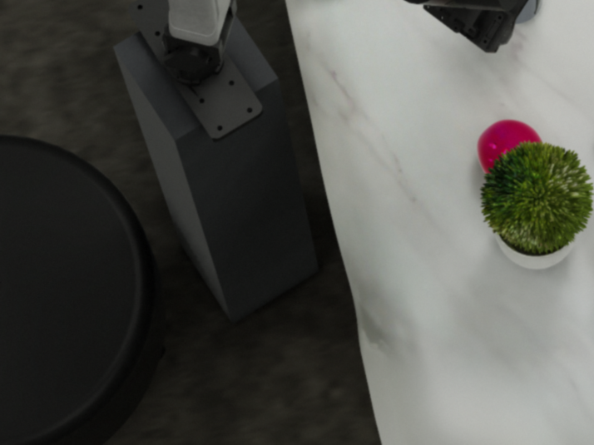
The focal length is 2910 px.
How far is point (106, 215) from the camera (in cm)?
383.8
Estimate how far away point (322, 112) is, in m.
3.353
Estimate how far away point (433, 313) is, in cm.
324.5
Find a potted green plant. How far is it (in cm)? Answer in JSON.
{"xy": [551, 218], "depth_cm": 306.1}
